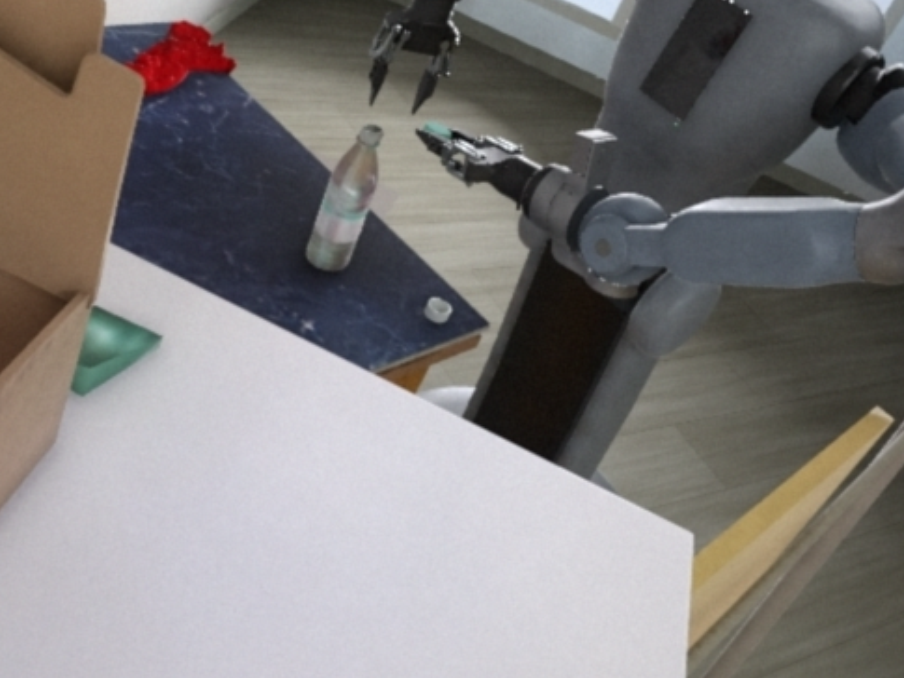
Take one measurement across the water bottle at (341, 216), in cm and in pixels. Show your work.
Real size ≈ 20.7 cm
Opposite edges: (324, 269), (372, 125)
Size in the image = √((372 − 324)² + (269 − 125)²) = 152 px
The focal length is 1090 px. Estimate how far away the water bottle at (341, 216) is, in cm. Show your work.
Depth = focal length × real size / size in the image = 1090 × 20.7 / 152 = 148.4 cm
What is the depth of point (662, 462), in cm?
254.6
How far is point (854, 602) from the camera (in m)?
2.386
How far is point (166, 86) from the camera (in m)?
1.664
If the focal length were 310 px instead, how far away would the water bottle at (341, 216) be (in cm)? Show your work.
Depth = focal length × real size / size in the image = 310 × 20.7 / 152 = 42.2 cm
